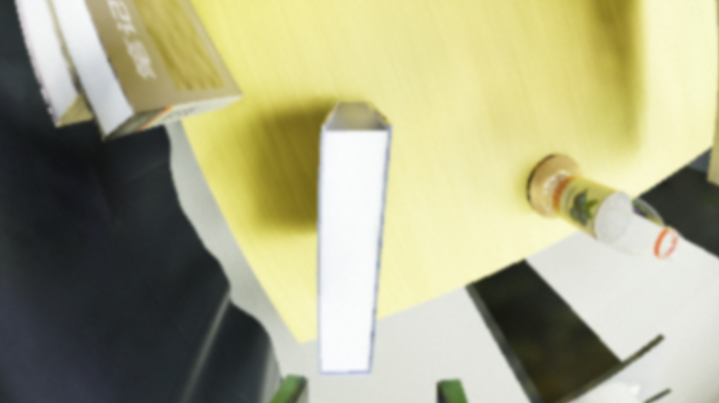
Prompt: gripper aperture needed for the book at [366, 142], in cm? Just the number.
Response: 3.5

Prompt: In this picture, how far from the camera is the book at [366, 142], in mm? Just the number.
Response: 178

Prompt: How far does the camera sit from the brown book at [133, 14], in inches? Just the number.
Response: 7.7

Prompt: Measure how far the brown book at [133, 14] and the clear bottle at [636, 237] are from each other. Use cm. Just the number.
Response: 48.1

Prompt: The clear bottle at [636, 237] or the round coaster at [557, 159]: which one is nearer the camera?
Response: clear bottle

